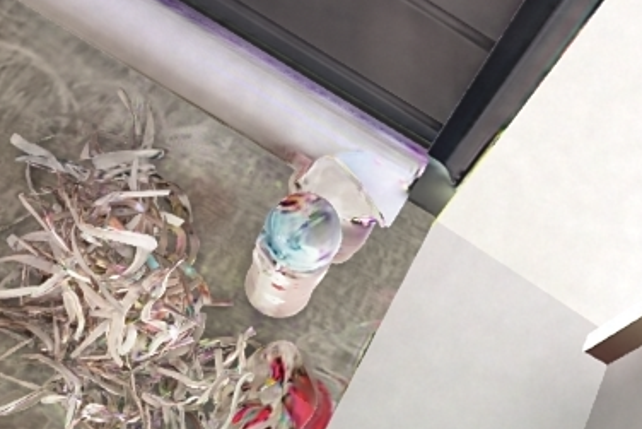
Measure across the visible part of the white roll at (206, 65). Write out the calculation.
True span ≈ 9.2 cm
Edge pixels: (184, 102), (228, 31)
Span in the image = sqrt((228 - 184)^2 + (102 - 31)^2) = 84 px
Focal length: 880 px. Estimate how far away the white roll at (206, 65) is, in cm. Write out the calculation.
Depth = focal length * true span / span in the image = 880 * 9.2 / 84 = 96.4 cm
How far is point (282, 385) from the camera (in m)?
0.909
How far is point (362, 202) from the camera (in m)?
0.924
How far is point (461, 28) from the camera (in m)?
0.845
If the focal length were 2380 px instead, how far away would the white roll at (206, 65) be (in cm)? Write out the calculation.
Depth = focal length * true span / span in the image = 2380 * 9.2 / 84 = 260.7 cm
